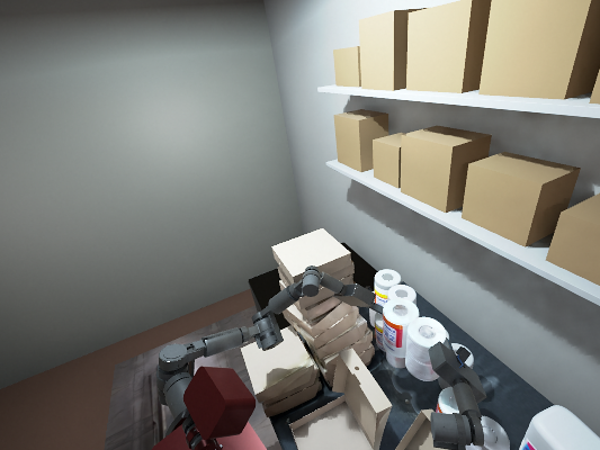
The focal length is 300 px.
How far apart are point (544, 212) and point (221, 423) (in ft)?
3.035

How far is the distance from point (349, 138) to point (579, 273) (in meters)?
1.088

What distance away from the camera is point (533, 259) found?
2.499ft

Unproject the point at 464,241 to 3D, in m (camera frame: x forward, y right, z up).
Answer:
(1.244, 0.723, -0.071)

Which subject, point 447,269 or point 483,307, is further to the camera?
point 447,269

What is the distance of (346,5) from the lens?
4.874ft

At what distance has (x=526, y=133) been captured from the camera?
34.42 inches

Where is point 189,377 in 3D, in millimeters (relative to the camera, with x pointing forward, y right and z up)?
(865, -305, -429)

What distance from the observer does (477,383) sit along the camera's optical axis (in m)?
0.749

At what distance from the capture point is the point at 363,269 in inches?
77.49

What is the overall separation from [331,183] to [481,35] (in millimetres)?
1565

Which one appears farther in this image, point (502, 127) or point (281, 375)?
point (281, 375)

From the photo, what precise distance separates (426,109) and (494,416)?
1235mm

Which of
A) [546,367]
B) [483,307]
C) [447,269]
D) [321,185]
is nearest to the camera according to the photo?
[546,367]

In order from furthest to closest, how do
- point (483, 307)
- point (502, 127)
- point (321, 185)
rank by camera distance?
1. point (321, 185)
2. point (483, 307)
3. point (502, 127)

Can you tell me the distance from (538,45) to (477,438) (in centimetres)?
86.0

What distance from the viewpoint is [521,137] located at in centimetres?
89.1

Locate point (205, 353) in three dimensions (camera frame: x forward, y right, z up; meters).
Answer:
(0.917, -0.277, -0.386)

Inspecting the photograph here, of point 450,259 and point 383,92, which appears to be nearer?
point 383,92

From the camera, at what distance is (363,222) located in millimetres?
2043

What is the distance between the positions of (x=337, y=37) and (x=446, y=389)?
177.0 centimetres

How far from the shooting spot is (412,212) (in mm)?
1509

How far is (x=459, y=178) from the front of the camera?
99.3cm
